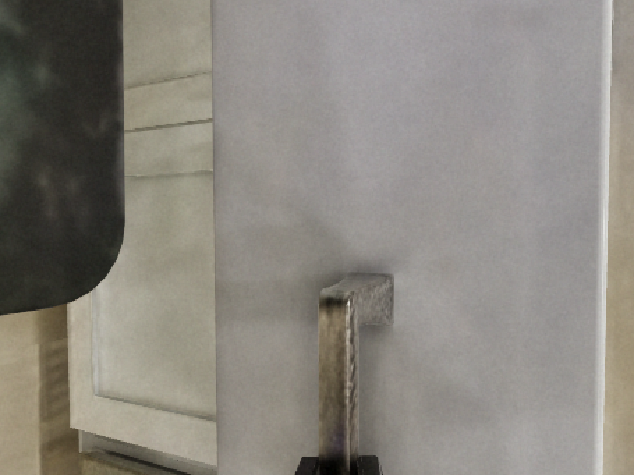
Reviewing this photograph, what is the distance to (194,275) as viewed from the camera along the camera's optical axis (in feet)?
2.22

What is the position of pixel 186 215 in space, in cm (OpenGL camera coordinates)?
(-17.2, 2.9, -68.2)

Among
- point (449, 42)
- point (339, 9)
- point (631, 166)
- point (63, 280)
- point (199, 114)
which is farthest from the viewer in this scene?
point (199, 114)

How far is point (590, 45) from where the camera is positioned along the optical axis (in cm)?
15.0

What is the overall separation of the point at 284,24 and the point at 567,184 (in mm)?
127

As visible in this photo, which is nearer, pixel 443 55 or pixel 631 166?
pixel 443 55

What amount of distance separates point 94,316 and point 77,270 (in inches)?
27.86

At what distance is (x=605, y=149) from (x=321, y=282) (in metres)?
0.11

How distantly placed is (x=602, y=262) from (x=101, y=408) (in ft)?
2.56

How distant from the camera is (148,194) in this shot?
71.8cm

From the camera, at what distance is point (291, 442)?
0.21 meters

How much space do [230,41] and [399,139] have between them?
0.09 m

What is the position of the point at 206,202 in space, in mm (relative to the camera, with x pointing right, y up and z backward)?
(-140, 44, -663)

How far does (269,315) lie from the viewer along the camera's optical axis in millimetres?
213

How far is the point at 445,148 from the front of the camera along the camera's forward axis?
0.17m

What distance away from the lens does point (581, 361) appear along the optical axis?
151mm

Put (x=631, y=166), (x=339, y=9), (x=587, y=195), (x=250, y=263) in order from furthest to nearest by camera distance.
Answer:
(x=631, y=166) → (x=250, y=263) → (x=339, y=9) → (x=587, y=195)

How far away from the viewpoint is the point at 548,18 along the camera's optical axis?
0.16 metres

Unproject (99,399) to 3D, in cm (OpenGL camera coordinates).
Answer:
(-32.1, -24.1, -76.7)

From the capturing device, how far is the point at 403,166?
18.1 cm

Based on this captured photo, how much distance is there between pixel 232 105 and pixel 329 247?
7.7cm

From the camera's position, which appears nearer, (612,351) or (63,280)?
(63,280)

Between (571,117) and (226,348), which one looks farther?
(226,348)
